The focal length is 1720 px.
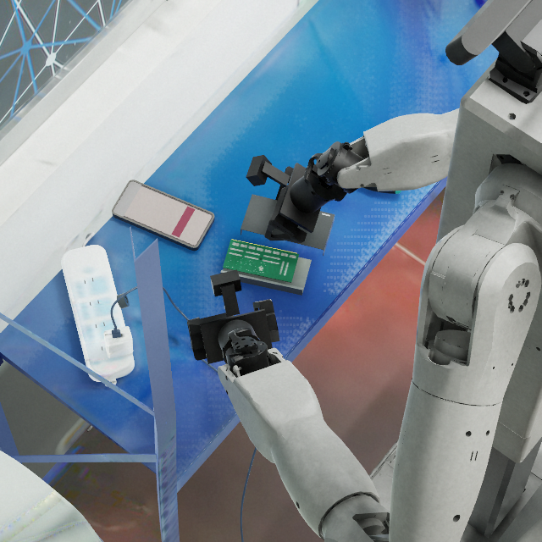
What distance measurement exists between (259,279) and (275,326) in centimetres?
23.1

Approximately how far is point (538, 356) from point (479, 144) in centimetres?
43.9

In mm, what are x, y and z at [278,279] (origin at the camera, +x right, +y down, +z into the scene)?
(12, 15, 2887)

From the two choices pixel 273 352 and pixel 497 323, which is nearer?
pixel 497 323

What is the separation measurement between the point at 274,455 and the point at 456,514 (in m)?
0.351

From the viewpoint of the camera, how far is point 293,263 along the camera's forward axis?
9.512ft

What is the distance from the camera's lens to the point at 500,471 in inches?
114.65

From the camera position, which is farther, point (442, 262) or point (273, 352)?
point (273, 352)

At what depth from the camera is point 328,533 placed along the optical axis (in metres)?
2.253

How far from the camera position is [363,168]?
2641mm

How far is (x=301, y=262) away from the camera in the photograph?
9.570ft

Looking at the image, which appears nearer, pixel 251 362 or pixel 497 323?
pixel 497 323

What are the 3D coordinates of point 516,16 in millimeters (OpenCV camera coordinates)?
(286, -297, 2013)

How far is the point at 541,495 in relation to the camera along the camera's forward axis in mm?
3070

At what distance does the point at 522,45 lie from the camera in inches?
79.10

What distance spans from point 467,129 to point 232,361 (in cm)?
57.6

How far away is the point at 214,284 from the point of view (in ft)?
8.479
